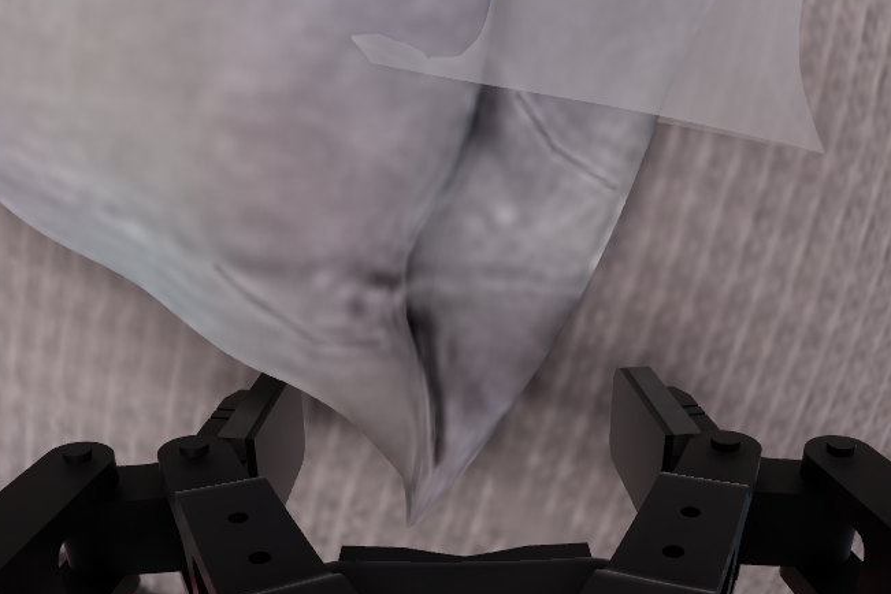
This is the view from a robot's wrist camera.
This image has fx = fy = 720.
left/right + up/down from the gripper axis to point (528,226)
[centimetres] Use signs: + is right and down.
(1.5, -3.9)
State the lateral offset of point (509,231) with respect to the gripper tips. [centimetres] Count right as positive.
1.1
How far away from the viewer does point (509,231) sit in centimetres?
15.0
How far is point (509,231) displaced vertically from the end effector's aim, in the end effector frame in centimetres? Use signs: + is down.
-3.8
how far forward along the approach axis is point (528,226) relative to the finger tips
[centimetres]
0.6
